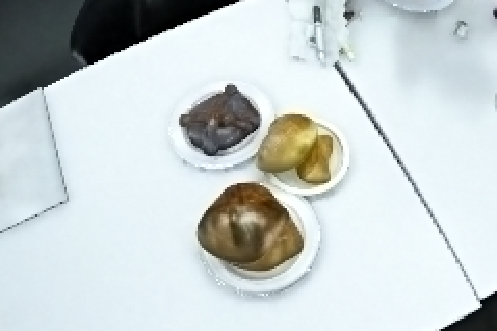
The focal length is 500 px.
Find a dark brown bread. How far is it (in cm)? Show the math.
Pixel: (240, 115)
Edges: (189, 141), (251, 102)
Span in the image = sqrt((251 - 189)**2 + (141 - 102)**2) = 73 px
Physical span ~ 12.6 cm
Depth = focal length * physical span / span in the image = 500 * 12.6 / 73 = 86.3 cm
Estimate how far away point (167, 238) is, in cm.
79.4
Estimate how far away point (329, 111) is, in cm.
84.6
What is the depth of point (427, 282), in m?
0.69
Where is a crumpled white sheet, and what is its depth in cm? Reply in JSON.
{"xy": [306, 1], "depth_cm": 95.6}
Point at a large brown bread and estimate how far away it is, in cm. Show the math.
Pixel: (238, 207)
Edges: (214, 257), (271, 191)
Span in the image = sqrt((271 - 214)**2 + (257 - 191)**2) = 87 px
Physical span ~ 12.6 cm
Depth = focal length * physical span / span in the image = 500 * 12.6 / 87 = 72.4 cm
